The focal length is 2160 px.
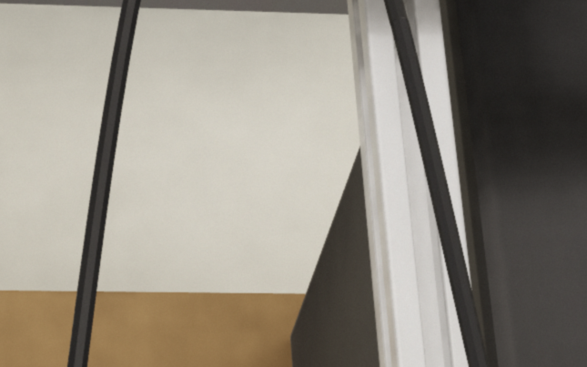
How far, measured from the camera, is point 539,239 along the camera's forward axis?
0.592 m

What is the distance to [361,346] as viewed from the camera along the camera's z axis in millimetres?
746

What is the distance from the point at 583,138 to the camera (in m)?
0.610

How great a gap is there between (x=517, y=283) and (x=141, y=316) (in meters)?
0.335

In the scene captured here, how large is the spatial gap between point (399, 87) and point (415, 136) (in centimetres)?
1.4

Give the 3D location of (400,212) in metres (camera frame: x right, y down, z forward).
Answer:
(0.026, 0.007, 0.522)

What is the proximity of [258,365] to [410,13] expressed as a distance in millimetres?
359

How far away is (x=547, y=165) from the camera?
23.78 inches

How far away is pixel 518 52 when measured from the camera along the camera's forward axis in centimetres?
62.1

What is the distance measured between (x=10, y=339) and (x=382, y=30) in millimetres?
376

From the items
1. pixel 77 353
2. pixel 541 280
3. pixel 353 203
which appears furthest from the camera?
pixel 353 203

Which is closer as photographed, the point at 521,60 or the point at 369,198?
the point at 369,198

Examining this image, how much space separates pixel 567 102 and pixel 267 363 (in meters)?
0.308

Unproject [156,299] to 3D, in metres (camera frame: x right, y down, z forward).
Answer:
(-0.057, 0.048, 0.900)

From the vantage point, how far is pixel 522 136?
0.607 metres

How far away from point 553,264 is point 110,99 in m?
0.170

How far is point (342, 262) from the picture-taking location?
784 mm

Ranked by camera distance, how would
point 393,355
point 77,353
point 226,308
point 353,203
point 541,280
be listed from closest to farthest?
point 77,353
point 393,355
point 541,280
point 353,203
point 226,308

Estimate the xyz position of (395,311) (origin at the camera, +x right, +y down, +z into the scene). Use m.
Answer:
(0.024, 0.030, 0.509)

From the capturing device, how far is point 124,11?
1.571ft

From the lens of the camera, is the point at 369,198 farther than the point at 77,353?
Yes

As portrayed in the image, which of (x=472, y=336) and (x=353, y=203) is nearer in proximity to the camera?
(x=472, y=336)

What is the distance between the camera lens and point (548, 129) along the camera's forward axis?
61.0 cm
